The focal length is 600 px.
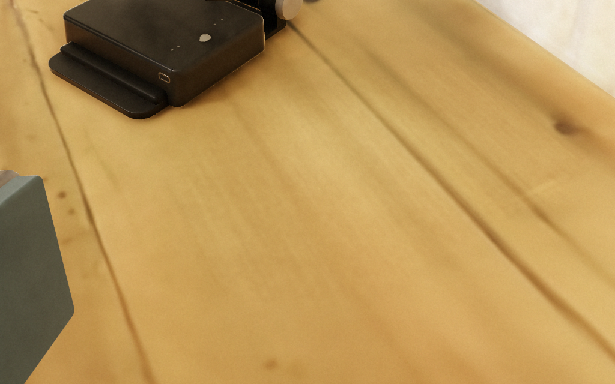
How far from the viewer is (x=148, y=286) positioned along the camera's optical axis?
23.7 centimetres

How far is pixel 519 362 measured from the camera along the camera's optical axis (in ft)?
0.70

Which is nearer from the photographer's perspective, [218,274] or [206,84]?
[218,274]

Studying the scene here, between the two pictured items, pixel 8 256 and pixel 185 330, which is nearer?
pixel 8 256

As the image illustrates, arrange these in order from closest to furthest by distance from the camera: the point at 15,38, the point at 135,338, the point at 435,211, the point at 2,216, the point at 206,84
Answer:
1. the point at 2,216
2. the point at 135,338
3. the point at 435,211
4. the point at 206,84
5. the point at 15,38

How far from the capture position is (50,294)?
0.262ft

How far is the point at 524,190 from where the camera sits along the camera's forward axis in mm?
274

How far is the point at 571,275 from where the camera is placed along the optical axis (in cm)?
24.2

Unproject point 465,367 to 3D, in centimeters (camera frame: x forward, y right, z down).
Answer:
(21.4, 5.6, 6.2)

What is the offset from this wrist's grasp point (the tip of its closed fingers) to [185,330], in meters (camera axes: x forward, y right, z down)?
(0.143, -0.050, 0.046)

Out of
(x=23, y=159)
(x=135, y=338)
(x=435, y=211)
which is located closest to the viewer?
(x=135, y=338)

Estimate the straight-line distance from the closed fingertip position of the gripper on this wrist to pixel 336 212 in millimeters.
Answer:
185

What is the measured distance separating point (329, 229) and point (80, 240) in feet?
0.35

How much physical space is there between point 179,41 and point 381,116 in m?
0.11

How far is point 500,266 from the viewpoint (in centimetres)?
24.4

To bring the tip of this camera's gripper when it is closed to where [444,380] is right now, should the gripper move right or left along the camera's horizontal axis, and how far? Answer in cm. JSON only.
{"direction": "right", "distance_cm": 4.3}

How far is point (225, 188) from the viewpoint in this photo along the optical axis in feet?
0.90

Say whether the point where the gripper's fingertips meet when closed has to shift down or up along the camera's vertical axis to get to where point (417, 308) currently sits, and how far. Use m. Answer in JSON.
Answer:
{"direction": "down", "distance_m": 0.039}

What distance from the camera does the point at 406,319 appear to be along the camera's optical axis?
227mm

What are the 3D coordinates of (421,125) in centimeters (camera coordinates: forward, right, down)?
(30.6, 5.8, -3.4)

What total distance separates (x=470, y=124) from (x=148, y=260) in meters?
0.17

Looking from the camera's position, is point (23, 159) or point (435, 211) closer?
point (435, 211)

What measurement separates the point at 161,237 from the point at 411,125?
0.448 ft

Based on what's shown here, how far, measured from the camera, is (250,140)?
0.978 ft

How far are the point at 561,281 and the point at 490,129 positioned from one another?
0.306 feet

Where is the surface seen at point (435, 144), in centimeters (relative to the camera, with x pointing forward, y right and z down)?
(29.6, 6.3, -2.3)
